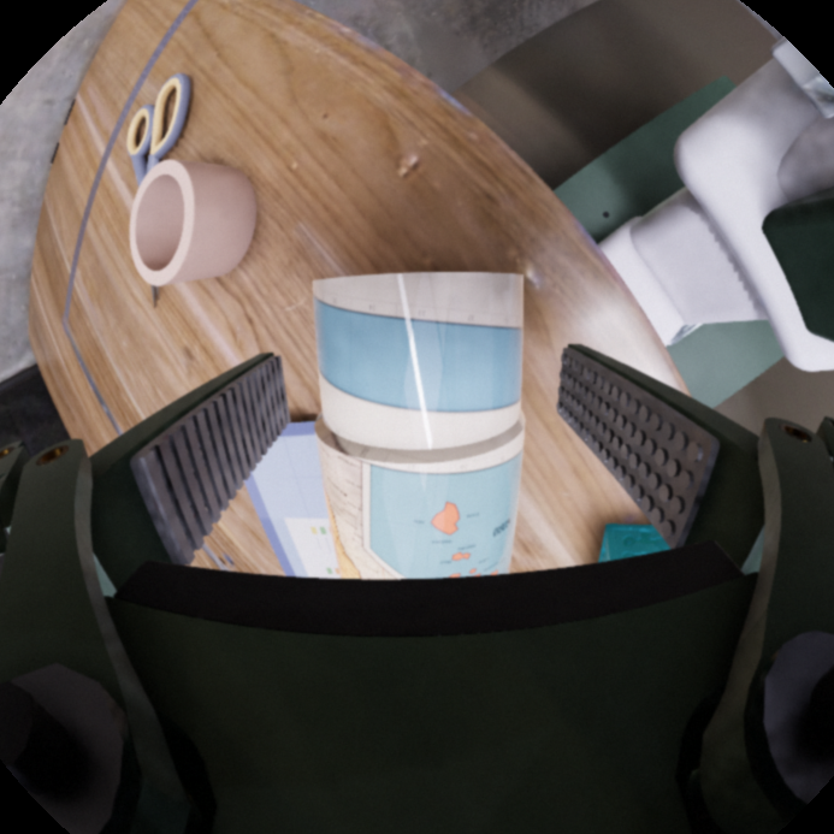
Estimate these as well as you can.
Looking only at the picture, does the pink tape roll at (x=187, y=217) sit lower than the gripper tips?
No.

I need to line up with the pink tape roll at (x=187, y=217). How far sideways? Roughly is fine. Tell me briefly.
Should be 12 centimetres to the left.

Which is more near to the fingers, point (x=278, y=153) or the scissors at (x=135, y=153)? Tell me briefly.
Point (x=278, y=153).

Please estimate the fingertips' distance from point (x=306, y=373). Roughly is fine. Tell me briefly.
About 12 centimetres straight-line.

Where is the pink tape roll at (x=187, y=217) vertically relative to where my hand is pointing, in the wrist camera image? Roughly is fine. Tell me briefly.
Around 8 centimetres up, I think.

